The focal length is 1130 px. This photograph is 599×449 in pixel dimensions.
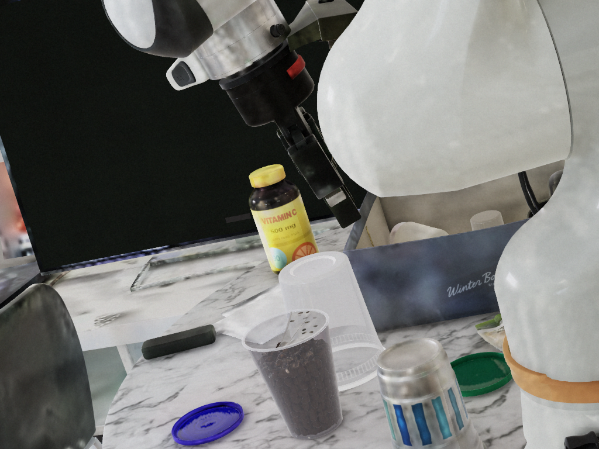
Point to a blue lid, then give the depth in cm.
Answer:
(187, 431), 133.4 cm

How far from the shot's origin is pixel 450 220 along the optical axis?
166.2 centimetres

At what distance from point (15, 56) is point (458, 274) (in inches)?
49.88

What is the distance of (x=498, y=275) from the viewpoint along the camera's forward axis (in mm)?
683

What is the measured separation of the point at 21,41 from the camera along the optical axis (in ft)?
7.540

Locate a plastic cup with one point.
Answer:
(304, 404)

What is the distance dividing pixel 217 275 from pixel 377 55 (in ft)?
5.476

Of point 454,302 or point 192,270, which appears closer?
point 454,302

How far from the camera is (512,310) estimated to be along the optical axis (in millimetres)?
666

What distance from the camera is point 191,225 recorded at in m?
2.318

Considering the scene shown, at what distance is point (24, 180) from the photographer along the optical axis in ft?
7.839

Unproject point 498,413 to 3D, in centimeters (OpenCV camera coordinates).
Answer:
(20.7, 19.6, 118.0)

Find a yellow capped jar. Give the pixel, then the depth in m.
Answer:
(275, 219), 1.702 m

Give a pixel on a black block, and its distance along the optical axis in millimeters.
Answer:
[196, 336], 1565 millimeters

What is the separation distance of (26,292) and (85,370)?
0.787 feet

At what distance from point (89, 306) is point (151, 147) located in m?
0.345

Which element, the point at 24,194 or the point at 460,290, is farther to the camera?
the point at 24,194

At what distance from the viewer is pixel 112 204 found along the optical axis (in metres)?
2.351

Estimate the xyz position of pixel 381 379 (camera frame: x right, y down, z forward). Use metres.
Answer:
(0.078, 0.147, 1.077)

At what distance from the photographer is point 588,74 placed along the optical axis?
595 mm
